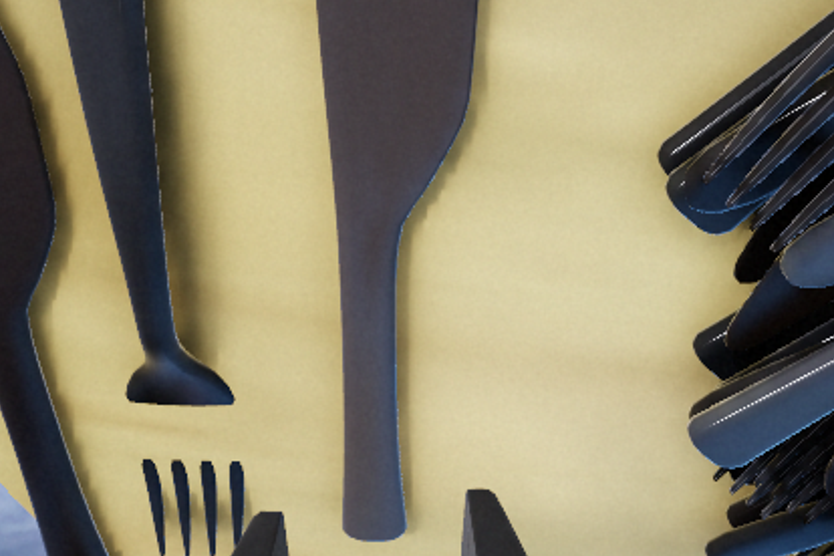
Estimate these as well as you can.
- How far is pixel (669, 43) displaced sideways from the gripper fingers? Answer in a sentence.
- Taken left-right from the claw, pixel (669, 43) is located 4.0 centimetres right.
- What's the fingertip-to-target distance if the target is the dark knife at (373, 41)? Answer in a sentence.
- The dark knife at (373, 41) is located 6.3 centimetres from the end effector's fingertips.
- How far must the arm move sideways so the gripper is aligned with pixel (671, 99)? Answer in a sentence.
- Laterally, pixel (671, 99) lies away from the gripper tips by 4.2 centimetres right.
